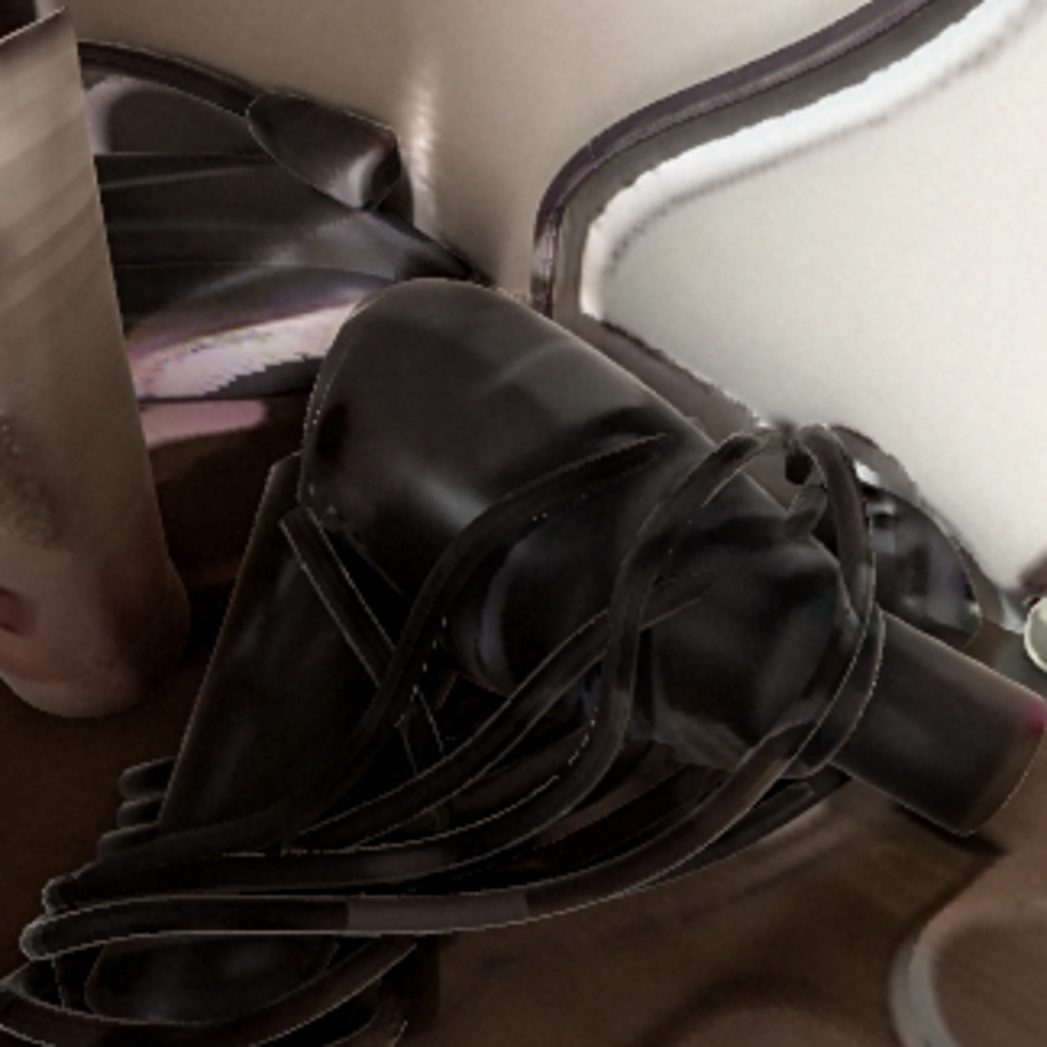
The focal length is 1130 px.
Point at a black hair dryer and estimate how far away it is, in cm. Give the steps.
Location: (489, 483)
Opposite edges: (236, 579), (673, 810)
Size in the image = √((673 − 236)² + (810 − 579)²) = 494 px
True size ≈ 11.2 cm
Distance = focal length × true size / size in the image = 1130 × 11.2 / 494 = 25.6 cm
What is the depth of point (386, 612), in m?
0.248
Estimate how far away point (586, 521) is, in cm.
23.1
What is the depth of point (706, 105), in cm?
21.5
